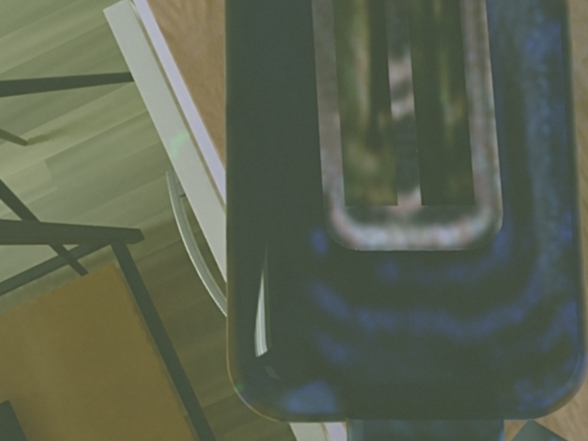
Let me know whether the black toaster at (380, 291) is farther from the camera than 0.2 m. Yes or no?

no

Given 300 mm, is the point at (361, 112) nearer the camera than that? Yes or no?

yes

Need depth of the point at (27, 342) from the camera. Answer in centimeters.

112.0 cm

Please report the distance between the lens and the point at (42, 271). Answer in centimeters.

113.9 cm

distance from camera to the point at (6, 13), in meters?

1.309 m

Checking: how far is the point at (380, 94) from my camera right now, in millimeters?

153 mm

